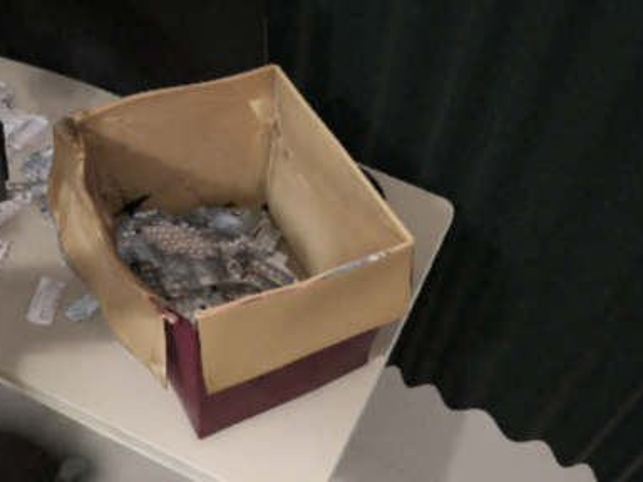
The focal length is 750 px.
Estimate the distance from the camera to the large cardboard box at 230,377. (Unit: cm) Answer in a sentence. The depth is 87.8 cm.
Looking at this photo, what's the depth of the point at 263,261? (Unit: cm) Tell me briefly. 122.1 cm, roughly.
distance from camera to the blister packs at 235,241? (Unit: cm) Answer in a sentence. The camera is 122.1 cm from the blister packs at 235,241.
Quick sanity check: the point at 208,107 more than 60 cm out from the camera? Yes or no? yes
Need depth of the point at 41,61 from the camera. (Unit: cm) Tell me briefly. Somewhere near 138.1 cm.
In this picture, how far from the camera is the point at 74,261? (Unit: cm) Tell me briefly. 100.9 cm or so.
